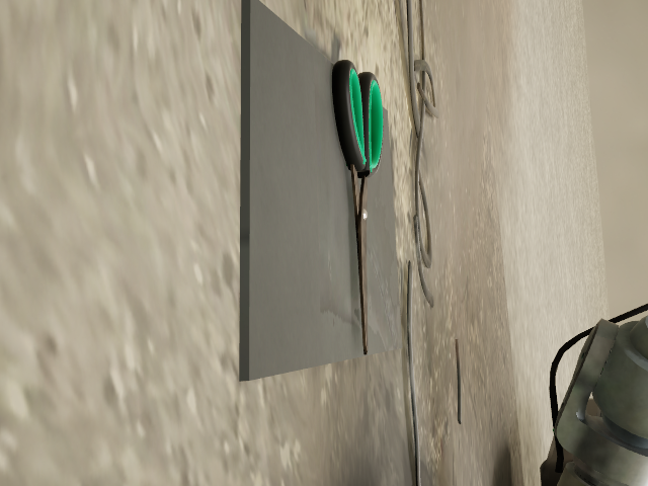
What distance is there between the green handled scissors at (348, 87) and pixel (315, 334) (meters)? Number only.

0.169

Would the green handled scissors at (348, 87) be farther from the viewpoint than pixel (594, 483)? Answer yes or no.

No.

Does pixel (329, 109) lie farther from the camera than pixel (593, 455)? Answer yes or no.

No.

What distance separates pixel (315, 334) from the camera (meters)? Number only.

0.781

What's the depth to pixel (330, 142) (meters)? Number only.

0.856

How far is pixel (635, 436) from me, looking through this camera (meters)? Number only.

1.092

